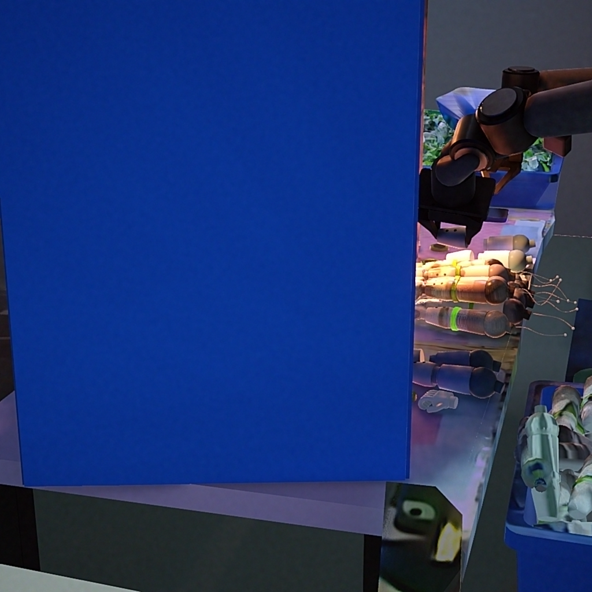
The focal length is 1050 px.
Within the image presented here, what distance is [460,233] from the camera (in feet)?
4.767

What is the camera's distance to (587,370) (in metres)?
2.380

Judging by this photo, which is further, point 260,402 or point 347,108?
point 260,402

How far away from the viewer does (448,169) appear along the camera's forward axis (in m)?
1.319

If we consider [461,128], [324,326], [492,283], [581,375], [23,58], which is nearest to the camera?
[23,58]

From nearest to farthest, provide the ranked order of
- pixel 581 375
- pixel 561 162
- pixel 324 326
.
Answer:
pixel 324 326 < pixel 561 162 < pixel 581 375

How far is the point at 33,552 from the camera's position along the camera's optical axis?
1.244 meters

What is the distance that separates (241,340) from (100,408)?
0.158 meters

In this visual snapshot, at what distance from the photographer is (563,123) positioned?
119.9 centimetres

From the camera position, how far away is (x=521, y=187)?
2.157m

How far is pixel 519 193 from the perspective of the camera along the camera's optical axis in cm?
216.8

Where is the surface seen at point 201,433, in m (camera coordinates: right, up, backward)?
(-0.095, -0.139, -1.061)

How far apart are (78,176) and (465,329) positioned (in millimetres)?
689

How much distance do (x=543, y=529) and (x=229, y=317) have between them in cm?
39.4

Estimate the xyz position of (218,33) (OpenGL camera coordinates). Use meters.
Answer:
(-0.069, 0.234, -0.940)

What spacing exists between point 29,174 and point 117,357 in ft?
0.643

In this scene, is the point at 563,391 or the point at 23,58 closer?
the point at 23,58

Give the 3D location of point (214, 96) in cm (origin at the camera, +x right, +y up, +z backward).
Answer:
(-7.4, 18.1, -95.7)

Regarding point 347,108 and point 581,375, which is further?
point 581,375

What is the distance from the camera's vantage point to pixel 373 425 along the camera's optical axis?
3.488 feet

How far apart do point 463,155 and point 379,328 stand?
35.3cm

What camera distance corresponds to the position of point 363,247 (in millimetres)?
1007

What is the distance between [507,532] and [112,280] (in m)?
0.481
